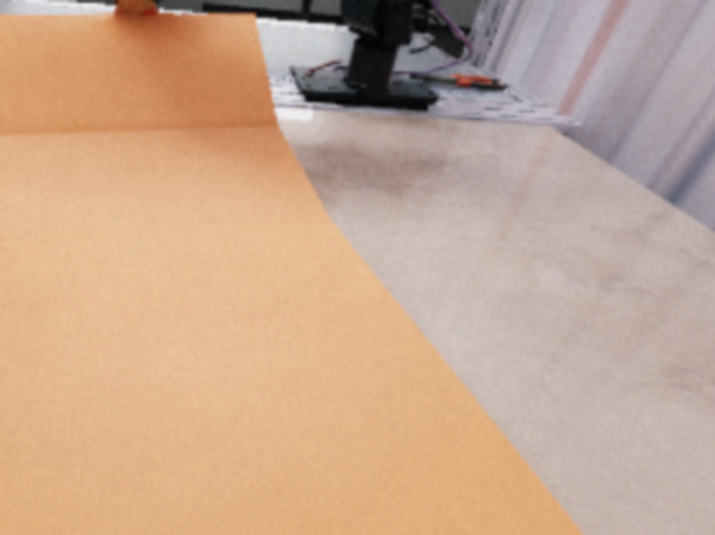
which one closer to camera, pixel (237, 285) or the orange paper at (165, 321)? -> The orange paper at (165, 321).
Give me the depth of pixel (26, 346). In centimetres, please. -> 24 centimetres.
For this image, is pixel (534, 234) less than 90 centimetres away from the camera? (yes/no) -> Yes.
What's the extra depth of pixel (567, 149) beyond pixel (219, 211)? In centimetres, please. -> 33 centimetres.
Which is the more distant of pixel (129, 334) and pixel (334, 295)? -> Pixel (334, 295).
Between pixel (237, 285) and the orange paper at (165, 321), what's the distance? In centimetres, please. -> 6 centimetres.
